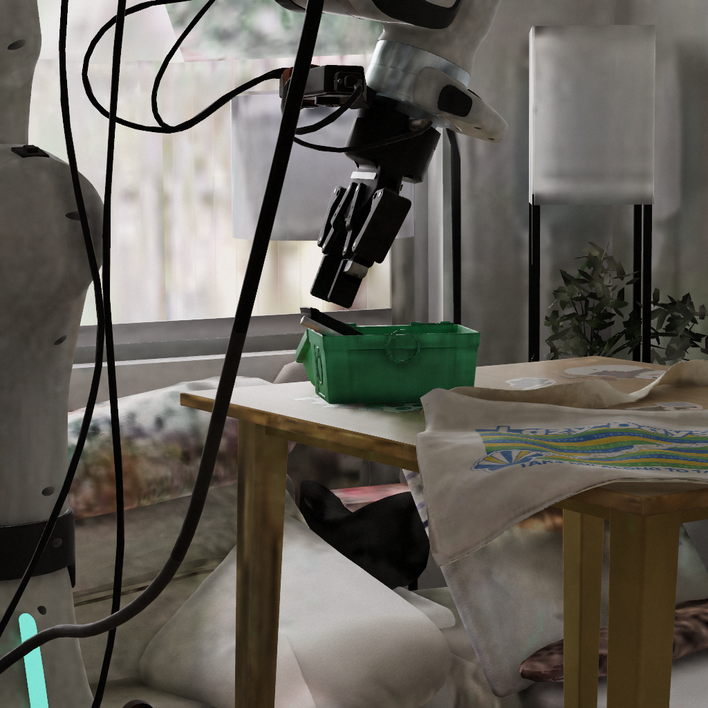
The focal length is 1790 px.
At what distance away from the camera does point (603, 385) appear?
1521mm

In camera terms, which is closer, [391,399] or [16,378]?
[16,378]

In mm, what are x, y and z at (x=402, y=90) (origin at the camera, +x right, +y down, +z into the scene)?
(41, -223, 1514)

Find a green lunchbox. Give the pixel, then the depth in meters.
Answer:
(384, 370), 1.533 meters

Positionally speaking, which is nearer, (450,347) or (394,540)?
(450,347)

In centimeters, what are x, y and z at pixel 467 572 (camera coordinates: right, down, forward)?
(15.9, 30.6, 250.7)

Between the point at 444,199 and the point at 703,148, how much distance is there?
50.2cm

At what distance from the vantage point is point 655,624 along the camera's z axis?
1.194 meters

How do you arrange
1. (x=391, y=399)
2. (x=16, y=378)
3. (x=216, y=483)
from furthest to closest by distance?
(x=216, y=483), (x=391, y=399), (x=16, y=378)

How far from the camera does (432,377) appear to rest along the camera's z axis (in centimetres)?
154.3

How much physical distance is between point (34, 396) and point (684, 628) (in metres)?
1.626

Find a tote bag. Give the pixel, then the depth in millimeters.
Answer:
(508,436), 1302 millimeters

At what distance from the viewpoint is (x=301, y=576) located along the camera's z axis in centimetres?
274.3

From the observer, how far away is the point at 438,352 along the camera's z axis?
1540 millimetres

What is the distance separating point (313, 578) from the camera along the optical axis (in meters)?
2.742

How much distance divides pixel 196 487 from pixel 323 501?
8.186 feet

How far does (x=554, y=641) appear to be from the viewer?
256.3cm

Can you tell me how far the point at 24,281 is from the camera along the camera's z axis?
108.9 centimetres

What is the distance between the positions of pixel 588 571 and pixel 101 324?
88.1cm
